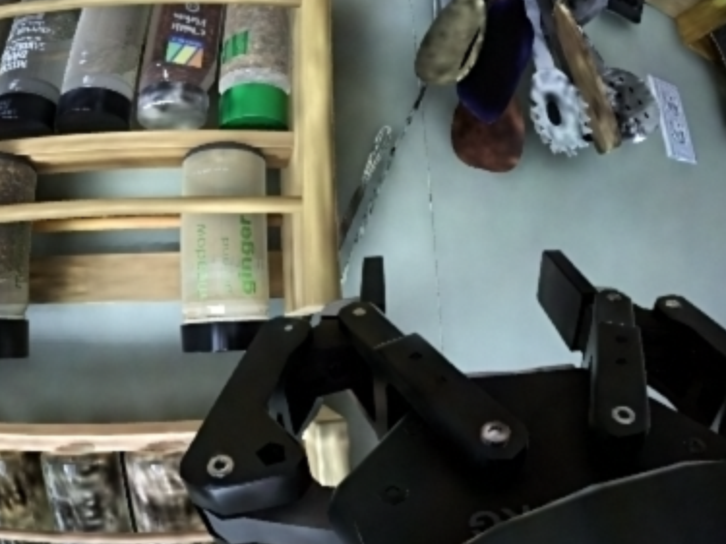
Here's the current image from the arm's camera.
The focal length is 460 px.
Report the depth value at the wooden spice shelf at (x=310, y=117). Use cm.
The camera is 21.6 cm from the wooden spice shelf at (x=310, y=117).

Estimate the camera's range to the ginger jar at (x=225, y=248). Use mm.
213 mm or so.

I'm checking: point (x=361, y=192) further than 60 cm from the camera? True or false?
False

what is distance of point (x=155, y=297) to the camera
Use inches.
Roughly 10.4 in from the viewpoint.

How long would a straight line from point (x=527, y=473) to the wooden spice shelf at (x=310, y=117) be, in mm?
Around 190 mm, point to point.

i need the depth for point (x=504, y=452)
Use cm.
Roughly 7.0 cm from the viewpoint.

